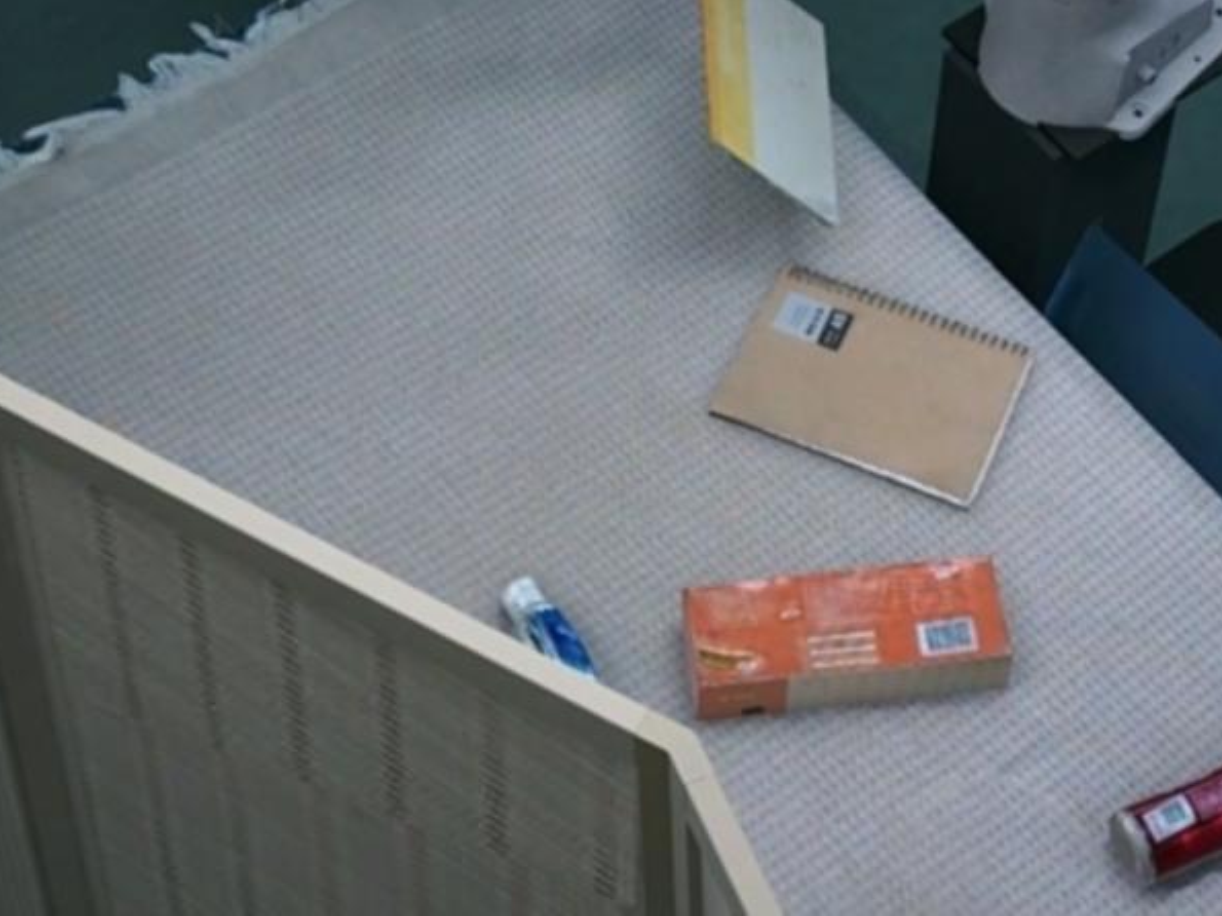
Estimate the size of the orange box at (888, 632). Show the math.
Actual span ~ 23.3 cm
Opposite edges: (686, 654), (1003, 620)
Span in pixels = sqrt((1003 - 686)**2 + (654 - 620)**2) = 319 px
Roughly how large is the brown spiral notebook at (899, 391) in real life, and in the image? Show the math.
Actual span ~ 21.3 cm
Opposite edges: (748, 335), (1004, 431)
Span in pixels = sqrt((1004 - 748)**2 + (431 - 335)**2) = 273 px
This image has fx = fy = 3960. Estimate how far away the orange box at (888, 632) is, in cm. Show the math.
Depth = focal length * actual span / span in pixels = 3960 * 23.3 / 319 = 289.2 cm
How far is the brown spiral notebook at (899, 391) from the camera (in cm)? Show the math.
Depth = focal length * actual span / span in pixels = 3960 * 21.3 / 273 = 309.0 cm
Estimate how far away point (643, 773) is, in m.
1.818
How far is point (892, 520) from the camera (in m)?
2.989
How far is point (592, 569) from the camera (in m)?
2.945
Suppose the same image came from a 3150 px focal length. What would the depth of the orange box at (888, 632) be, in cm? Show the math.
Depth = focal length * actual span / span in pixels = 3150 * 23.3 / 319 = 230.1 cm
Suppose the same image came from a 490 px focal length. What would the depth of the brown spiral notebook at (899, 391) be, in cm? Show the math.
Depth = focal length * actual span / span in pixels = 490 * 21.3 / 273 = 38.2 cm
